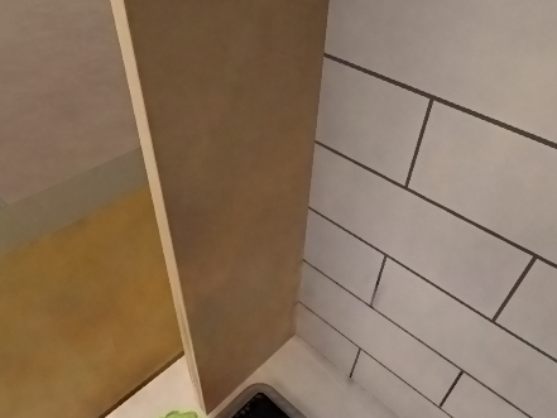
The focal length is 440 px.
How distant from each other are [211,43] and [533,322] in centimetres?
14.3

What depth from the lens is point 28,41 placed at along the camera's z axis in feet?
2.069

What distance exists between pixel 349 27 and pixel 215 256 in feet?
0.318

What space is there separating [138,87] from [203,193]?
4.6cm

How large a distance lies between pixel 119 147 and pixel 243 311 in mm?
289

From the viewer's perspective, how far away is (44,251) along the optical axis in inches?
6.56

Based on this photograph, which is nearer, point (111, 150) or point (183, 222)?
point (183, 222)

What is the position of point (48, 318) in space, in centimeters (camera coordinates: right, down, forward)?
(-9.6, 4.6, 18.3)

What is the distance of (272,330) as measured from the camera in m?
0.253

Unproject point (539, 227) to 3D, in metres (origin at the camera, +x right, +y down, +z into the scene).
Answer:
(0.082, 0.006, 0.137)

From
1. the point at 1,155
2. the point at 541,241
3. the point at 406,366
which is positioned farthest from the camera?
the point at 1,155

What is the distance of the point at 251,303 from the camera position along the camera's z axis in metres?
0.218

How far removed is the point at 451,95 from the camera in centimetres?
13.9

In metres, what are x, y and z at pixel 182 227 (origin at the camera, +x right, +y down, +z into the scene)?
(-0.033, 0.007, 0.153)

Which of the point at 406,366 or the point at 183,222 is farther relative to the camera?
the point at 406,366

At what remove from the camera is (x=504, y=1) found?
4.62 inches

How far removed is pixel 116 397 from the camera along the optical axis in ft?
0.803

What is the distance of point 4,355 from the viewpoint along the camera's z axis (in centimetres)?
17.5

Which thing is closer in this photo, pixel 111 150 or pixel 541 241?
pixel 541 241

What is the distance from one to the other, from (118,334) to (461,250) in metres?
0.167

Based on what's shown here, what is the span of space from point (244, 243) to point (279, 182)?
0.097 feet

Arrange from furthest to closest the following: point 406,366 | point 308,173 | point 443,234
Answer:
point 406,366 → point 308,173 → point 443,234

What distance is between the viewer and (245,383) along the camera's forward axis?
258 millimetres
